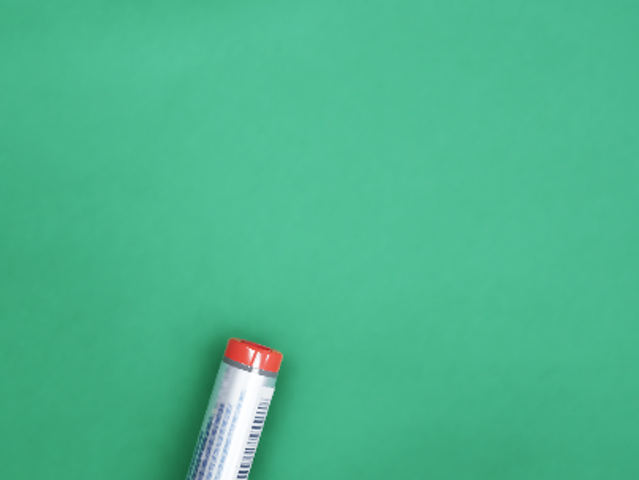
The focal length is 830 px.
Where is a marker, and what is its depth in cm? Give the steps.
Pixel: (220, 425)
Edge pixels: (204, 420), (259, 437)
Apparent size = √((259 - 204)² + (437 - 420)²) = 58 px
Physical size ≈ 1.7 cm
Depth = focal length × physical size / apparent size = 830 × 1.7 / 58 = 24.3 cm
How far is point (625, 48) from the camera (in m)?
0.247
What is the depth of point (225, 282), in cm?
25.4
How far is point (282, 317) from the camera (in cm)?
25.2
